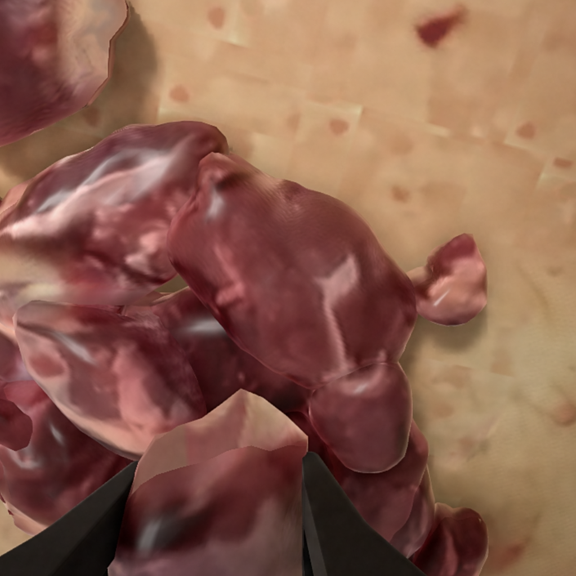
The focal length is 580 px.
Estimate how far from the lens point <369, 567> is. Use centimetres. About 7.1 centimetres.
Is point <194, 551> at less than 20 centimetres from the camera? Yes.
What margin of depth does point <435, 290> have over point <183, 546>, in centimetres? About 7.7 centimetres.
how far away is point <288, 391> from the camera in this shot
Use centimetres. Around 17.8 centimetres.
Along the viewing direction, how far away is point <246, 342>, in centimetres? Roughly 16.4 centimetres.
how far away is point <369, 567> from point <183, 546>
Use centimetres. They're about 3.9 centimetres apart.
